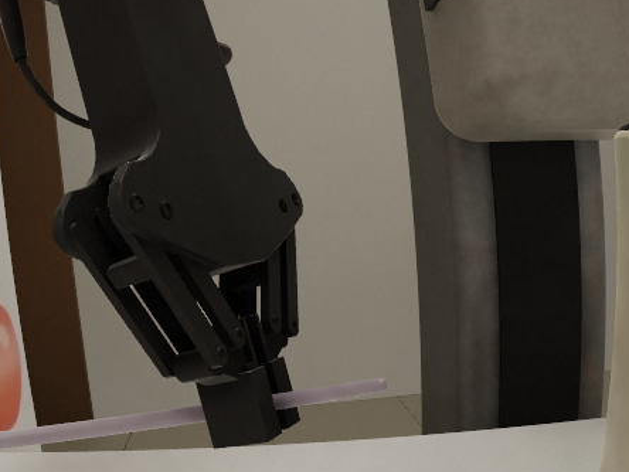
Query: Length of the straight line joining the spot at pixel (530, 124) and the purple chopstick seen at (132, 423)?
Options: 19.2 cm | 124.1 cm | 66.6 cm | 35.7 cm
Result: 35.7 cm
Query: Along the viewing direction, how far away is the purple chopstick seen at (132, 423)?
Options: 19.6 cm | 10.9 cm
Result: 19.6 cm
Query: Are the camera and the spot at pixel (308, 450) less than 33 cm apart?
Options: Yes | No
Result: No
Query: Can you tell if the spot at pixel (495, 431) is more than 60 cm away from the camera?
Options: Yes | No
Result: No
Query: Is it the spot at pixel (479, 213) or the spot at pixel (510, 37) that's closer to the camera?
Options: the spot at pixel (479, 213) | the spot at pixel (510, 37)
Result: the spot at pixel (510, 37)
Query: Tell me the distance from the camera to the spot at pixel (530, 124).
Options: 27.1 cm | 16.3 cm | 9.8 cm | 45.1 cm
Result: 45.1 cm
